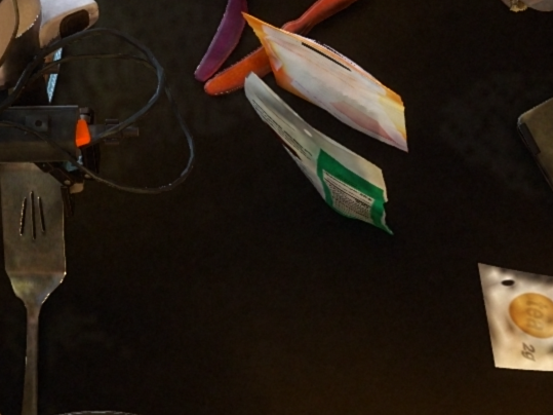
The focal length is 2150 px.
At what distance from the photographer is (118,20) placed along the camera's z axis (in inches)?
74.50

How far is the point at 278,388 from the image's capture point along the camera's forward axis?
1.809 meters

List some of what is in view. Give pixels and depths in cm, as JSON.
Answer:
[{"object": "white orange snack pouch", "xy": [352, 97], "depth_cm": 178.0}, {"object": "small white packet", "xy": [523, 303], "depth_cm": 180.8}, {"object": "metal spatula", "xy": [27, 257], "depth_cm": 183.9}, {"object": "green grey snack pouch", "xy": [354, 175], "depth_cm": 166.8}, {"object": "purple plastic knife", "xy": [234, 15], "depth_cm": 188.2}]

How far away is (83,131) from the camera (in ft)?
5.341

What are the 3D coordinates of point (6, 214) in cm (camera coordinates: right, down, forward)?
(-22.8, 0.6, 182.8)

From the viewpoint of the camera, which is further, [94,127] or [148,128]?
[148,128]

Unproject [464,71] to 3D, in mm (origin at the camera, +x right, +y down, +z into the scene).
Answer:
(163, -118, 1861)

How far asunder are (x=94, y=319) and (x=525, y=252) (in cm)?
37.1

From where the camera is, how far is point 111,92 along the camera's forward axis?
73.92 inches

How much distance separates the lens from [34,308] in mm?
1833

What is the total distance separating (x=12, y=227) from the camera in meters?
1.832

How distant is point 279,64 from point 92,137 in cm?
25.4

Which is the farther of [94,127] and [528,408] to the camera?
[528,408]

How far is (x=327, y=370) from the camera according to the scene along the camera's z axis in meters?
1.810

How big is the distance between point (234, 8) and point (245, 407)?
13.76 inches

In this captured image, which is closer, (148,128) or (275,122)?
(275,122)

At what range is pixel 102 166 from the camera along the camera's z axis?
6.112 feet

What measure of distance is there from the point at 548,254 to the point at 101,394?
15.61 inches
